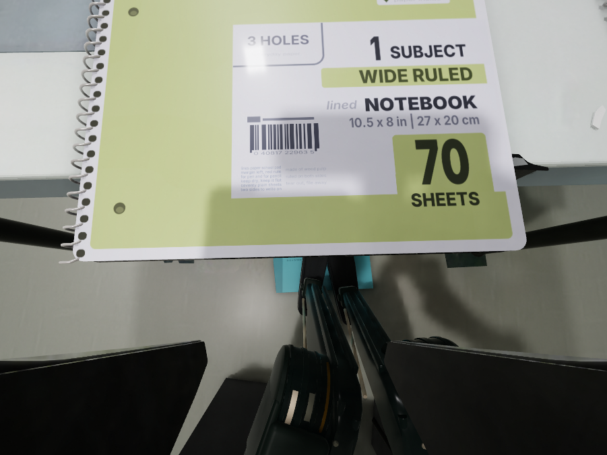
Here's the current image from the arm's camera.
Prompt: How far must I translate sideways so my jaws align with the green notebook @ (x=411, y=122)?
Response: right by 5.7 centimeters

Prompt: Along the approach direction, how far must the gripper still advance to reach the green notebook @ (x=411, y=122)?
Response: 5.4 centimeters

Prompt: In the end effector's frame, what displacement reaches the spot at pixel (x=350, y=87)?
Response: right by 2.8 centimeters, up by 10.5 centimeters and forward by 6.3 centimeters

Prompt: Seen from my wrist camera, is the green notebook @ (x=411, y=122) above or below my line, and how far?
Response: up by 8.9 centimeters

